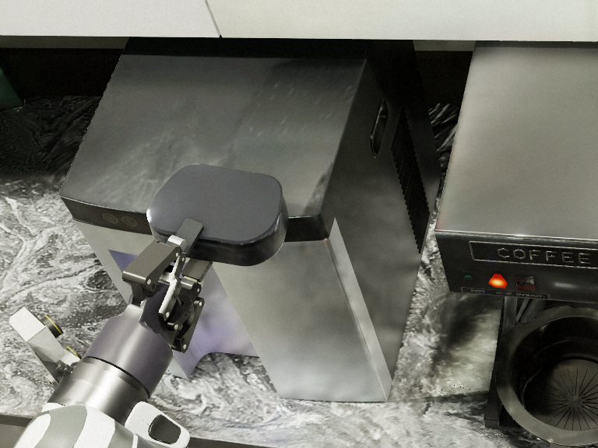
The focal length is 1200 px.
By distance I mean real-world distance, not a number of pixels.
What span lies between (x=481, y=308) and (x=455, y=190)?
18.26 inches

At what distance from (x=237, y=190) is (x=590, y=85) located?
1.244 feet

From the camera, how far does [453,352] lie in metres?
1.596

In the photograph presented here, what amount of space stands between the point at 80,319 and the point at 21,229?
0.740 feet

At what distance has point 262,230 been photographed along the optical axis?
46.47 inches

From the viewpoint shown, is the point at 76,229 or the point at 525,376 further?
the point at 76,229

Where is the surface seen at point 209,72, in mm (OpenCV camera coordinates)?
(-106, -180, 1425)

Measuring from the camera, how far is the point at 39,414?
1026 millimetres

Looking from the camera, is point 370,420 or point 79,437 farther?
point 370,420

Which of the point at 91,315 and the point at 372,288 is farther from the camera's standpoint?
the point at 91,315

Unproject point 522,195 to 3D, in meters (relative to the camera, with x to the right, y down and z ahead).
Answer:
(0.219, -0.028, 1.173)

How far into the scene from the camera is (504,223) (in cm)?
115.9

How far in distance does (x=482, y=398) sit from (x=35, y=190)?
32.86 inches

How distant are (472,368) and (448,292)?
0.126 meters

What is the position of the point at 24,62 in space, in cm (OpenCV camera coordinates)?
(-46.5, -27.4, 202.8)

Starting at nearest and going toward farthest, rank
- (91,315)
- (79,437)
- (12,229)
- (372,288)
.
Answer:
(79,437), (372,288), (91,315), (12,229)

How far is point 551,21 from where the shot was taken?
1241 mm

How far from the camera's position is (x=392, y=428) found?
155.0 centimetres

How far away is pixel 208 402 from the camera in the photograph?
1640 millimetres

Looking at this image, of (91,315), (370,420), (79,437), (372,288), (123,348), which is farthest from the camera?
(91,315)

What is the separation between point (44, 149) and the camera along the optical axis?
2011mm

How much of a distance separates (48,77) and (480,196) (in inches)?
42.39

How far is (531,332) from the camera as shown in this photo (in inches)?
58.37
